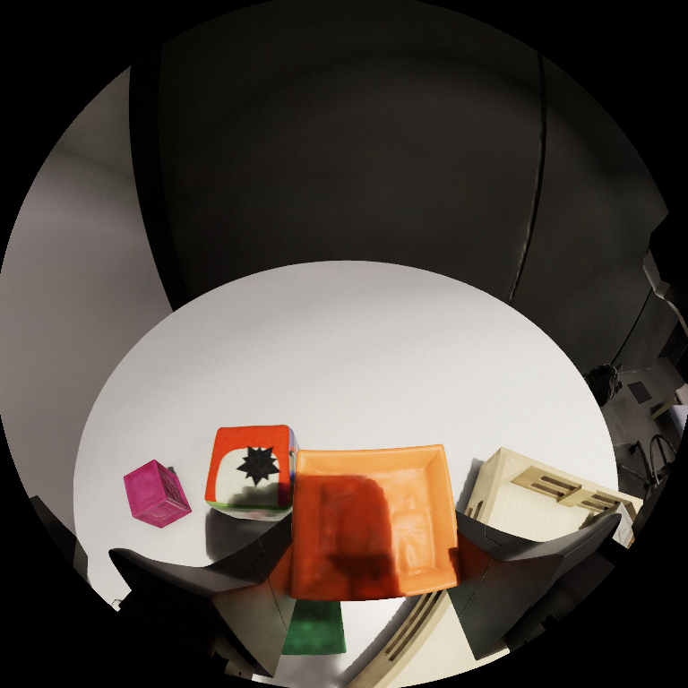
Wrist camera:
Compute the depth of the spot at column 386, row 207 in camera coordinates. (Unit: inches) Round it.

It's about 28 inches away.

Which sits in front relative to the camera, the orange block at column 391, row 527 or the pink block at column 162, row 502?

The orange block, I think.

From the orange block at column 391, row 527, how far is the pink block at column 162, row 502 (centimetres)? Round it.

Roughly 23 centimetres in a straight line.

